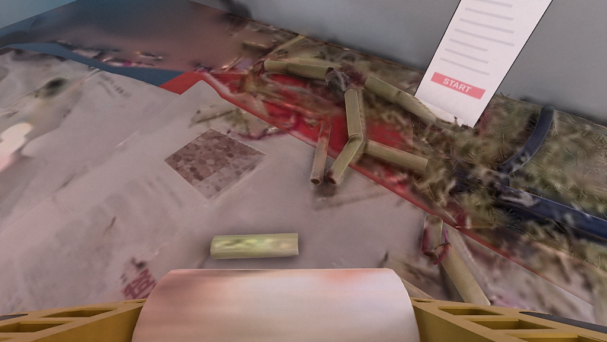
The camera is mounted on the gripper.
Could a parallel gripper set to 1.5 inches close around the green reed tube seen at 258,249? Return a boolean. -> True
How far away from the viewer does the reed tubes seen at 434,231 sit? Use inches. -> Around 7 inches
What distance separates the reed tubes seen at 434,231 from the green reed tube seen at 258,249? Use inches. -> Around 6 inches
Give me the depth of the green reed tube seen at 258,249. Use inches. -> Around 7 inches
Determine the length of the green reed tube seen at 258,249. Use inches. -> Around 3 inches
